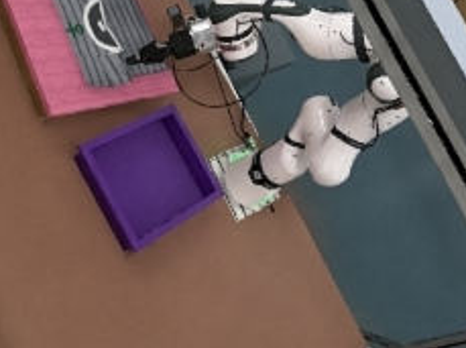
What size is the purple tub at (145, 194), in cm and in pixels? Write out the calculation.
Physical size ≈ 29.1 cm
Edge pixels: (121, 126), (175, 225)
Size in the image = sqrt((175 - 121)^2 + (225 - 126)^2) = 113 px
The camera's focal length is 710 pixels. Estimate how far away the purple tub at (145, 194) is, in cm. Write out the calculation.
Depth = focal length * physical size / size in the image = 710 * 29.1 / 113 = 182.8 cm
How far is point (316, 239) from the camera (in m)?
3.424
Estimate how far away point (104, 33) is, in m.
1.902
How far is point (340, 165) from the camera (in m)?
1.816
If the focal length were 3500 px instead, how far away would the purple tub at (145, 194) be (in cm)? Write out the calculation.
Depth = focal length * physical size / size in the image = 3500 * 29.1 / 113 = 901.3 cm
